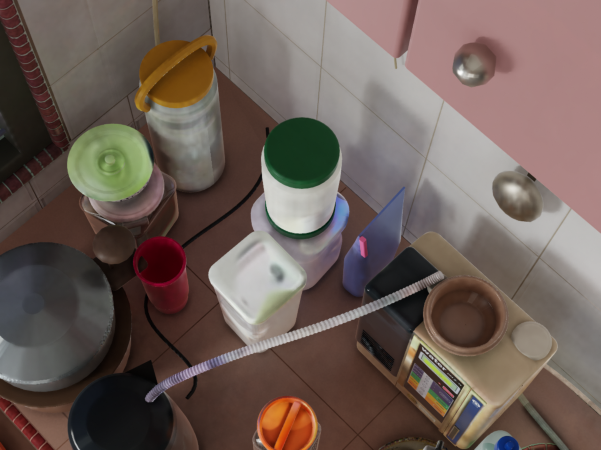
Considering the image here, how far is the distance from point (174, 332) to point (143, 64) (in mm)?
423

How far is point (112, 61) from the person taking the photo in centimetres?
156.3

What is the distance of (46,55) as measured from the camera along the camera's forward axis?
142.2cm

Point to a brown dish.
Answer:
(480, 325)

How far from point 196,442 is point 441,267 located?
17.28 inches

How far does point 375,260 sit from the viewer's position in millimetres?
1560

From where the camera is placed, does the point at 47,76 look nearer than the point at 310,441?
No

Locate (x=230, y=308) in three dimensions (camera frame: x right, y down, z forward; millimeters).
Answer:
(-100, 120, 1513)

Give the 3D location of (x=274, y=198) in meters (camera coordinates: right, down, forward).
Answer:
(-0.034, -0.036, 1.399)

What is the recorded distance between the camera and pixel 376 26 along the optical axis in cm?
69.1

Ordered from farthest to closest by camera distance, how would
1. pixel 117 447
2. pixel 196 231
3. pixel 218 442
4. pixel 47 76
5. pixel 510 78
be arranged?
pixel 196 231
pixel 218 442
pixel 47 76
pixel 117 447
pixel 510 78

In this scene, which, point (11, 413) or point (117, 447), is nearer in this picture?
point (117, 447)

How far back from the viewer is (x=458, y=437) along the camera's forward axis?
151.0 centimetres

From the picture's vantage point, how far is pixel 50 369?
1432 mm

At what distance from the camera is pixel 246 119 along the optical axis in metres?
1.793

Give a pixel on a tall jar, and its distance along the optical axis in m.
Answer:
(186, 151), 1.597 m

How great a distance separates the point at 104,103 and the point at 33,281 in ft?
1.064

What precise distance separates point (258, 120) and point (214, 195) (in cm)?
15.8

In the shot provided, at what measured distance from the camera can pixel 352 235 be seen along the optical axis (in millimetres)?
1716
